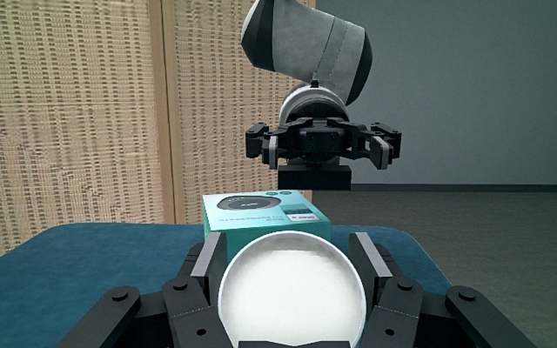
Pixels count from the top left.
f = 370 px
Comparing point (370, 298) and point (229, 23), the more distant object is point (229, 23).
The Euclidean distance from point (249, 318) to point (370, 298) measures 4.5 cm.
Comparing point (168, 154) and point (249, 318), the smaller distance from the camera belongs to point (249, 318).
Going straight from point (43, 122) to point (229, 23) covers 55.6 cm.
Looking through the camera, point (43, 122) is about 92.0 cm away.
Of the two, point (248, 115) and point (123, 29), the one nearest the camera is point (123, 29).
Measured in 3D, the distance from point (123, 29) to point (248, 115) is 42.2 cm.
